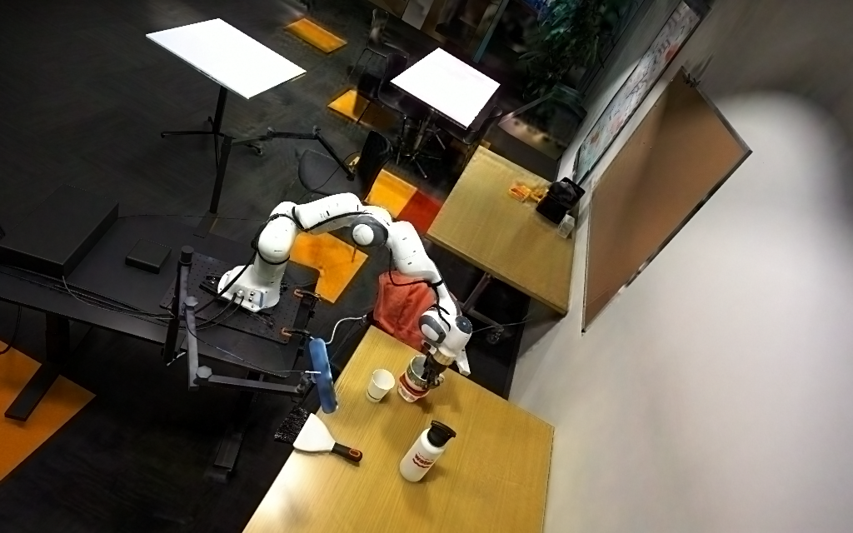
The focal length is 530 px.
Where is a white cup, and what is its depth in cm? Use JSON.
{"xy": [375, 391], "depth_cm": 193.6}
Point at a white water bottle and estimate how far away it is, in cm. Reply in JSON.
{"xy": [426, 455], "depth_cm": 170.4}
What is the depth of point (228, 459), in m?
2.253
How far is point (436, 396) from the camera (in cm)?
213.2
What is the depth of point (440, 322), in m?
1.755
